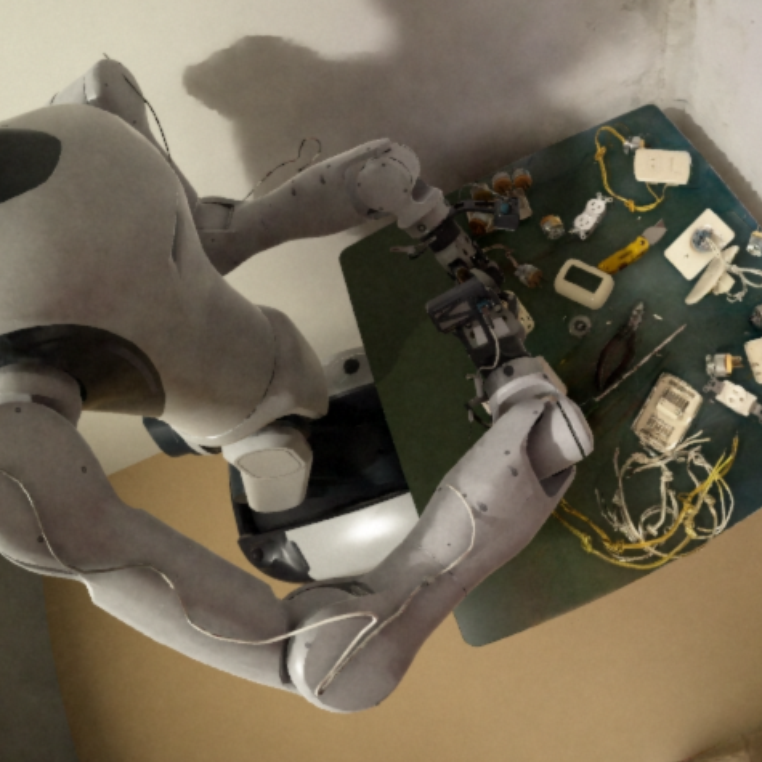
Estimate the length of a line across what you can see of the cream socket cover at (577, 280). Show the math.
Physical size: about 9.0 cm
Opposite edges: (559, 271), (607, 295)
Size in pixels = sqrt((607 - 559)^2 + (295 - 271)^2) = 54 px
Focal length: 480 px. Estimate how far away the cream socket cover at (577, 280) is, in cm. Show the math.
Distance = focal length * physical size / size in pixels = 480 * 9.0 / 54 = 80.0 cm
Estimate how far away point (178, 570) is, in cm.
28.0
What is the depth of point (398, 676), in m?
0.323
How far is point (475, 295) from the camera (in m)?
0.511
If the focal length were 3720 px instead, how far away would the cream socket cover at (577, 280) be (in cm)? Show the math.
Distance = focal length * physical size / size in pixels = 3720 * 9.0 / 54 = 620.0 cm
